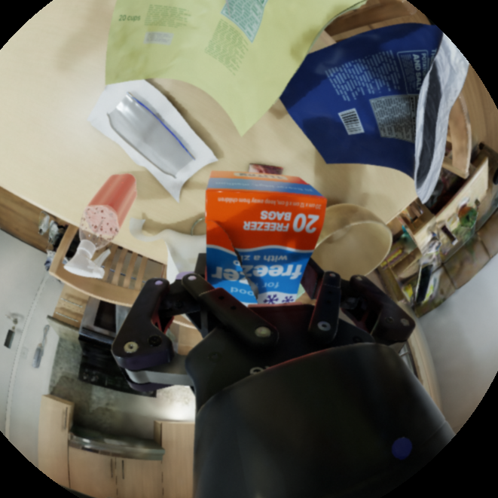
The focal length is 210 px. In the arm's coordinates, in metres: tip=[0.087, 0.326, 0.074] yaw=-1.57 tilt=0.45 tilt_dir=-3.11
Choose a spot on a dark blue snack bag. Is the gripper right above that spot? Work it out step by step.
Dark blue snack bag: at (403, 109)
Where the gripper would land: (249, 236)
Gap right in the picture ≈ 0.195 m
Gap up in the picture ≈ 0.147 m
Picture right, in the arm's axes = (cos(yaw), sin(yaw)) = (cos(-1.57), sin(-1.57)) = (0.001, -1.000)
Picture up, in the arm's axes = (-sin(yaw), cos(yaw)) = (1.000, 0.001)
Move = gap right × picture right + gap up × picture up = 0.195 × (0.001, -1.000) + 0.147 × (1.000, 0.001) = (0.147, -0.195) m
Goal = tip + move = (0.087, 0.326) + (0.147, -0.195) = (0.234, 0.131) m
Distance to move = √(0.147² + (-0.195)²) = 0.244 m
Lined up (within 0.02 m)? 0.244 ≥ 0.02, so no
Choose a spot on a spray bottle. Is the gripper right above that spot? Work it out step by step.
Spray bottle: at (93, 227)
Where the gripper would land: (249, 236)
Gap right in the picture ≈ -0.245 m
Gap up in the picture ≈ -0.076 m (measured in the arm's xy plane; from this camera angle, the point appears above the landing spot)
Picture right, in the arm's axes = (cos(yaw), sin(yaw)) = (cos(-1.57), sin(-1.57)) = (0.001, -1.000)
Picture up, in the arm's axes = (-sin(yaw), cos(yaw)) = (1.000, 0.001)
Move = gap right × picture right + gap up × picture up = -0.245 × (0.001, -1.000) + (-0.076) × (1.000, 0.001) = (-0.076, 0.245) m
Goal = tip + move = (0.087, 0.326) + (-0.076, 0.245) = (0.011, 0.571) m
Distance to move = √((-0.076)² + 0.245²) = 0.257 m
Lined up (within 0.02 m)? 0.257 ≥ 0.02, so no
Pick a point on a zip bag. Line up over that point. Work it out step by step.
Zip bag: at (166, 150)
Where the gripper would land: (249, 236)
Gap right in the picture ≈ -0.138 m
Gap up in the picture ≈ -0.016 m (measured in the arm's xy plane; from this camera angle, the point appears above the landing spot)
Picture right, in the arm's axes = (cos(yaw), sin(yaw)) = (cos(-1.57), sin(-1.57)) = (0.001, -1.000)
Picture up, in the arm's axes = (-sin(yaw), cos(yaw)) = (1.000, 0.001)
Move = gap right × picture right + gap up × picture up = -0.138 × (0.001, -1.000) + (-0.016) × (1.000, 0.001) = (-0.016, 0.138) m
Goal = tip + move = (0.087, 0.326) + (-0.016, 0.138) = (0.071, 0.464) m
Distance to move = √((-0.016)² + 0.138²) = 0.139 m
Already lined up (within 0.02 m)? 0.139 ≥ 0.02, so no
